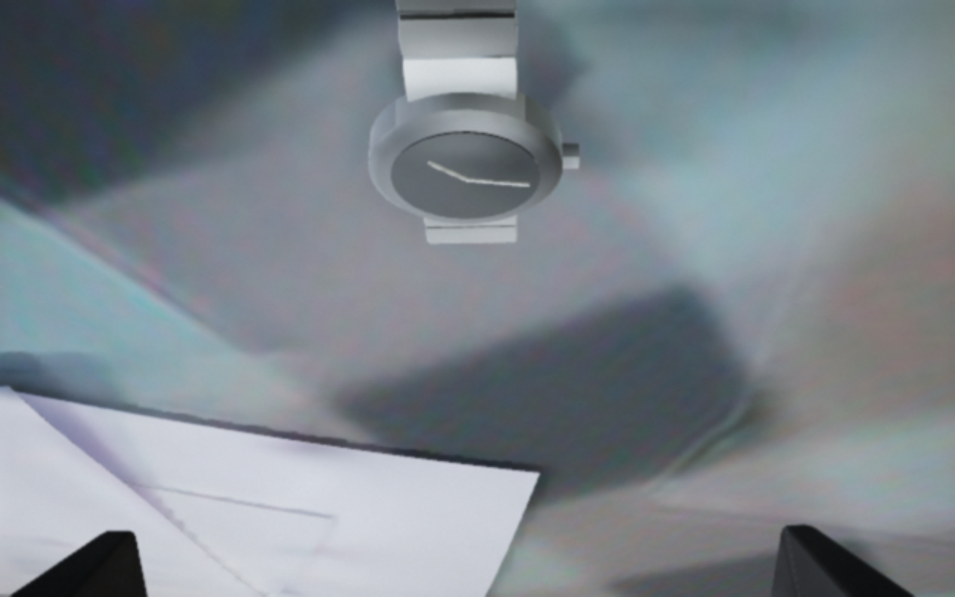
Is point (863,352) to your left, gripper-wise?
=> Nope
How far left or right should I steer the arm to line up with the paper sheet at (269,557)? Round it. Spell it out.
=> Left by seven centimetres
I need the offset from my fingertips to point (385,191) along my own left/right, up/down and forward/back axes. Round it. Spell it out.
=> Left by one centimetre, then up by one centimetre, then forward by eight centimetres
